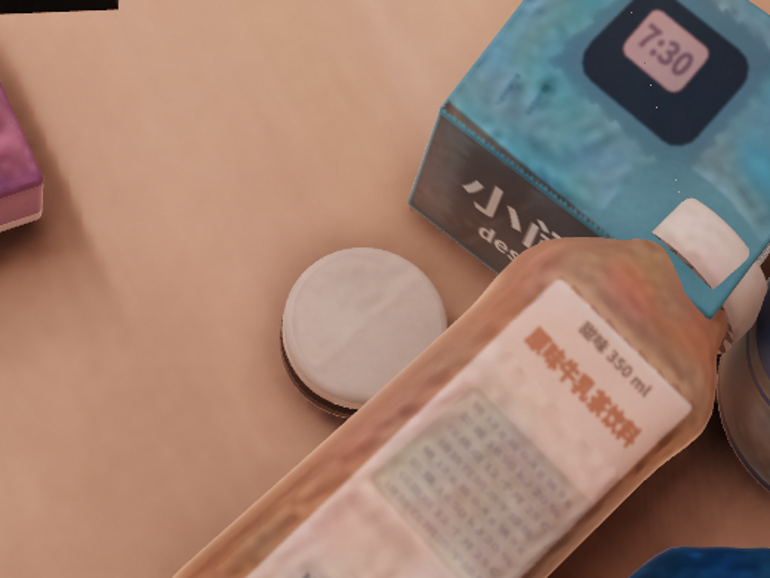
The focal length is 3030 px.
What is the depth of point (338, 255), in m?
0.771
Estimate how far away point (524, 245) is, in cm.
76.5
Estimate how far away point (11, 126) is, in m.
0.763
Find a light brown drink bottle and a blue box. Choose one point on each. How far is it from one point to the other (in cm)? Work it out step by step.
Light brown drink bottle: at (610, 372), depth ≈ 70.9 cm
Blue box: at (579, 111), depth ≈ 74.2 cm
Offset across the image ≈ 6.2 cm
Depth offset = 74.2 - 70.9 = 3.3 cm
Total distance = √(offset across the image² + depth offset²) = √(6.2² + 3.3²) = 7.0 cm
